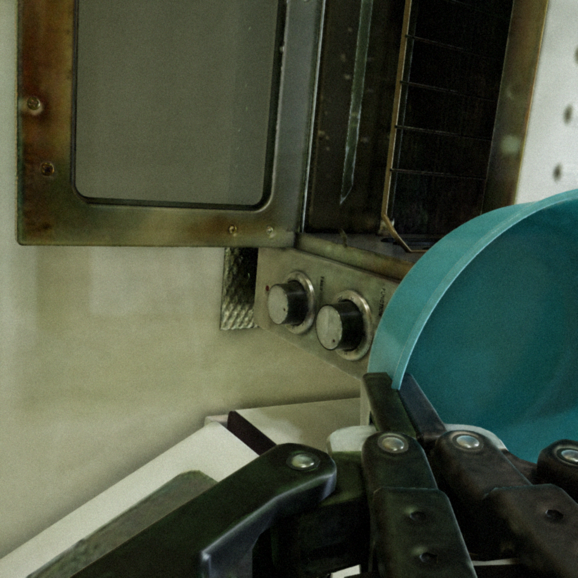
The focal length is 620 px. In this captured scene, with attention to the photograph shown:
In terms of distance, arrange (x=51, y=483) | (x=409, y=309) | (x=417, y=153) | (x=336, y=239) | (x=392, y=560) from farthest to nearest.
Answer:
1. (x=417, y=153)
2. (x=51, y=483)
3. (x=336, y=239)
4. (x=409, y=309)
5. (x=392, y=560)

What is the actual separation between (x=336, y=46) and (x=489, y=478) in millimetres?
392

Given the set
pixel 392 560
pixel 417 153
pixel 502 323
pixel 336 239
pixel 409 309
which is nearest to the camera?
pixel 392 560

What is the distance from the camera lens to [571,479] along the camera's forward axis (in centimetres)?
11.2

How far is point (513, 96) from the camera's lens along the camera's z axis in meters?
0.302

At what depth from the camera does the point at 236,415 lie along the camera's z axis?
0.515 metres

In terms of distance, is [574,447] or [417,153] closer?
[574,447]

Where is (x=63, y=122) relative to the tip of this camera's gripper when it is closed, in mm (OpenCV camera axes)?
(-156, -128, 195)

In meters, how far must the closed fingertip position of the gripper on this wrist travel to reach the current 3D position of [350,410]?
0.403

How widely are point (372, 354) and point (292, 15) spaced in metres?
0.320

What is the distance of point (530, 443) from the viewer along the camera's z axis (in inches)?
8.77

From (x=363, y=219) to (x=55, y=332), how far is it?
24.7 cm

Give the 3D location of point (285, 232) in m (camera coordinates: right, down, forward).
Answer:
(-0.003, -0.042, 0.458)

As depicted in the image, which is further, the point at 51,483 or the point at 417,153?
the point at 417,153

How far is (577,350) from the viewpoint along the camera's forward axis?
0.728ft

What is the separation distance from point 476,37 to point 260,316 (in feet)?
0.965

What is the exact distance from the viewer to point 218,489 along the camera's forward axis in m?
0.105

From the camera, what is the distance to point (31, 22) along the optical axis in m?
0.342

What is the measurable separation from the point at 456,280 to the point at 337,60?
298 mm

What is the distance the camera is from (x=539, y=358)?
0.219 meters

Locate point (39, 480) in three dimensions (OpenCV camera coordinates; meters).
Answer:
(-0.188, 0.144, 0.470)

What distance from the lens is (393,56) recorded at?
1.571ft

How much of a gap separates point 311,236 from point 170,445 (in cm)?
21.9

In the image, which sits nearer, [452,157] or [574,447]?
[574,447]

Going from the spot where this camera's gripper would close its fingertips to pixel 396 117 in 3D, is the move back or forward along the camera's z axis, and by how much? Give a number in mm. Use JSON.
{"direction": "forward", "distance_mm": 224}

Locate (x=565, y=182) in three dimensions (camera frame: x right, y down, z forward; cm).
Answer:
(14.3, -5.5, 32.3)

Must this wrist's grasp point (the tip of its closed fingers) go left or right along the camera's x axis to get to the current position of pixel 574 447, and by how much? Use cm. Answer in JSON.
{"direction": "right", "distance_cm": 3.0}
